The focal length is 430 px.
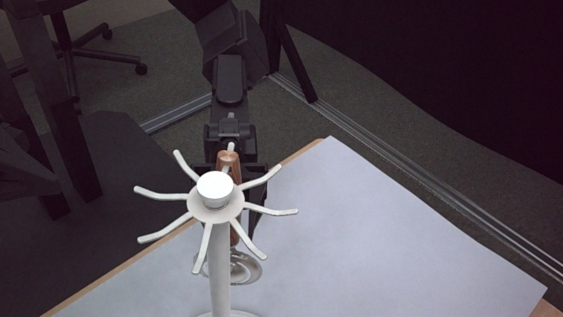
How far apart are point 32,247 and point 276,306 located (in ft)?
2.46

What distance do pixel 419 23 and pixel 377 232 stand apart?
1367 mm

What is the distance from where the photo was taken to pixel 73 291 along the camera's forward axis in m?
1.03

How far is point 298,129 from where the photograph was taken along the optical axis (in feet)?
6.18

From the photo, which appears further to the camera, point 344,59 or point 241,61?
point 344,59

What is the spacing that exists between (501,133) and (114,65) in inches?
70.49

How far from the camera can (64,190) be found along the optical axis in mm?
1234

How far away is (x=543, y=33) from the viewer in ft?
5.04

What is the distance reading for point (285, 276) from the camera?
2.377 ft

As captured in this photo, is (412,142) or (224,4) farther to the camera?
(412,142)

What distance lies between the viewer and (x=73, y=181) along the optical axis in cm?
120.4

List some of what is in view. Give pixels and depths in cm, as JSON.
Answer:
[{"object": "white hook stand", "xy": [217, 199], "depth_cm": 28.7}]

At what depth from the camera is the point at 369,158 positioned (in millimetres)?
1798

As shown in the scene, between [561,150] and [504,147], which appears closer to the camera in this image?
[561,150]

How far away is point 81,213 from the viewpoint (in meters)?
1.18

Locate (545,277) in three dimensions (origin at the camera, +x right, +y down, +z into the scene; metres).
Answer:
(0.901, 0.406, 1.473)

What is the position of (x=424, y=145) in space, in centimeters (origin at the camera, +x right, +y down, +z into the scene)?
(62.5, -5.6, 188.4)

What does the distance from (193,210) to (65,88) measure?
80.9 cm
